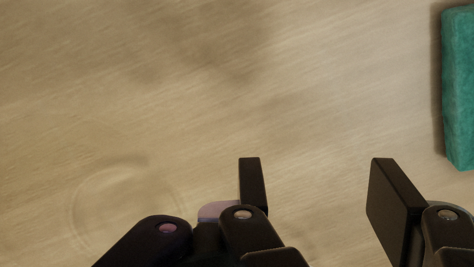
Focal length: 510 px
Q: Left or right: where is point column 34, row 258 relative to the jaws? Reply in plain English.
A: In the photo, point column 34, row 258 is found to the left of the gripper.
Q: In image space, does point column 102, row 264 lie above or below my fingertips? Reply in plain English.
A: In the picture, point column 102, row 264 is below the fingertips.
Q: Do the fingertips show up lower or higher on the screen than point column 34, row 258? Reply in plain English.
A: The fingertips are higher in the image.
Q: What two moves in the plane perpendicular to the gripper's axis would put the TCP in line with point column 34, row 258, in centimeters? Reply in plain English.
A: The in-plane displacement from the gripper axis to point column 34, row 258 amounts to 14.0 centimeters left and 9.4 centimeters down.
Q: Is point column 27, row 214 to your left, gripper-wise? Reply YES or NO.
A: YES
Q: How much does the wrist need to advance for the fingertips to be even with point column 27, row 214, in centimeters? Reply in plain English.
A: Projected onto the approach axis, the distance from the fingertips to point column 27, row 214 comes to 9.6 centimeters.
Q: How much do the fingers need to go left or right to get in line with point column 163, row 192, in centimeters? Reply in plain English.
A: Centering the tool tip on point column 163, row 192 calls for a sideways translation of 6.4 centimeters left.
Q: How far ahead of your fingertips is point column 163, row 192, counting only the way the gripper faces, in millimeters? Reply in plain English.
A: Along the gripper's pointing direction, point column 163, row 192 lies ahead of the fingertips by 95 millimeters.
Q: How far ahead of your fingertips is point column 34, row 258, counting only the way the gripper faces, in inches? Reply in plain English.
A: Only counting the approach direction, point column 34, row 258 is forward of the fingertip plane by 3.8 inches.
